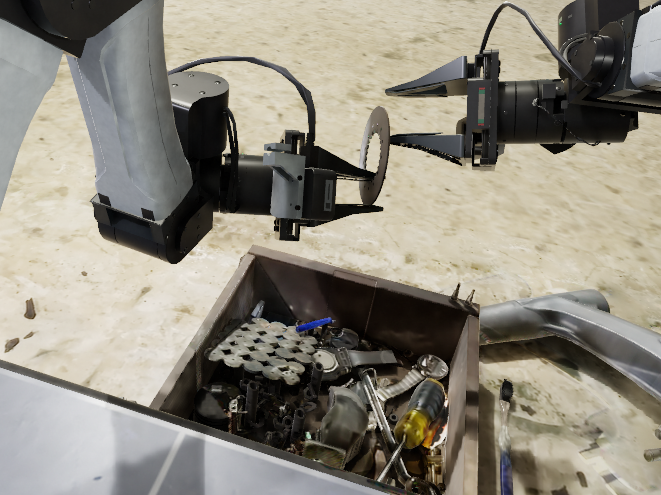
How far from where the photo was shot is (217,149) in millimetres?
506

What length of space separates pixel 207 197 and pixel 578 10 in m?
0.368

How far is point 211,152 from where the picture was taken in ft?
1.648

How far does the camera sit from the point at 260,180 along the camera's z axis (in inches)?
20.76

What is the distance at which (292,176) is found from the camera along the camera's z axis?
46.7cm

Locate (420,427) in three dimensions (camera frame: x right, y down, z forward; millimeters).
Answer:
(92, 187, 636)

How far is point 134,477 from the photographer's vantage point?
0.427 meters

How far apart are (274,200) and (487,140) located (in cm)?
19.5

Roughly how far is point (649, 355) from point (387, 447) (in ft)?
1.182

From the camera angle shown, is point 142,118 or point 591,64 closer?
point 142,118

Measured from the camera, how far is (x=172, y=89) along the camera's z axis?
0.471 metres

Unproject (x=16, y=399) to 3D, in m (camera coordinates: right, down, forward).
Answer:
(-0.250, 0.121, 0.457)

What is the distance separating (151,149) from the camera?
40.4 centimetres

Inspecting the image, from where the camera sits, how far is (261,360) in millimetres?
648

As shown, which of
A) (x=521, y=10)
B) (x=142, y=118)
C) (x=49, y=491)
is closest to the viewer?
(x=142, y=118)

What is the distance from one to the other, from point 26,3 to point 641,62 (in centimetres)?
38.0

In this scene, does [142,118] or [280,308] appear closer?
[142,118]
